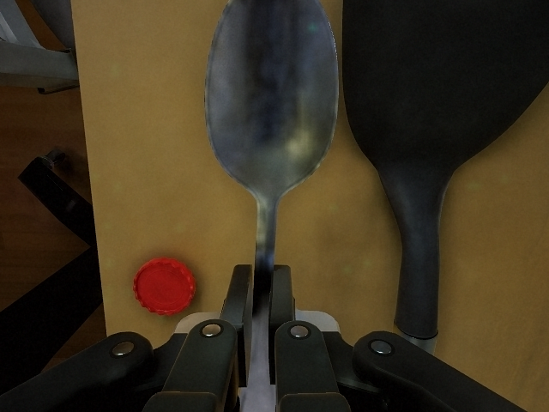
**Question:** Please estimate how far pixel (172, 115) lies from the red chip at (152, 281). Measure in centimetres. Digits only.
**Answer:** 8.7

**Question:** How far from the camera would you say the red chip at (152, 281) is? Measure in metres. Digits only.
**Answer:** 0.170

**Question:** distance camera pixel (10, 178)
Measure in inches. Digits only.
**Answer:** 36.2

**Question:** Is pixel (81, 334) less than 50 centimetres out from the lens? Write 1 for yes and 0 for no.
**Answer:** 0

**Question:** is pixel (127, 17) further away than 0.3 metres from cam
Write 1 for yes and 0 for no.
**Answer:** 0

